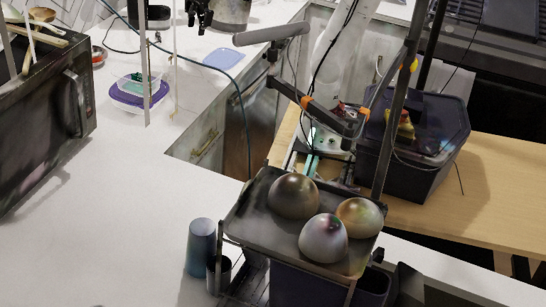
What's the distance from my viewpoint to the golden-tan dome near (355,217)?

108 cm.

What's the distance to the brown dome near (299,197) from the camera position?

111 cm.

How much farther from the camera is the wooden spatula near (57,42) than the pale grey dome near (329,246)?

31 cm.

